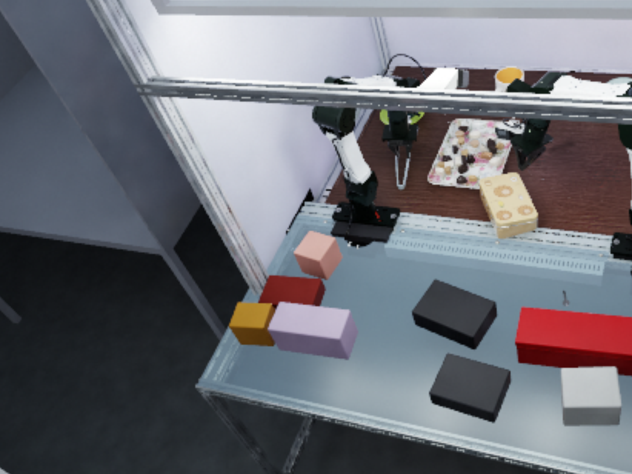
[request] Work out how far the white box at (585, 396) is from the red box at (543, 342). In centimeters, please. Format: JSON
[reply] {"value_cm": 16}
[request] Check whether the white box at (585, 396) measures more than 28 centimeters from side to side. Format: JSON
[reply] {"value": false}
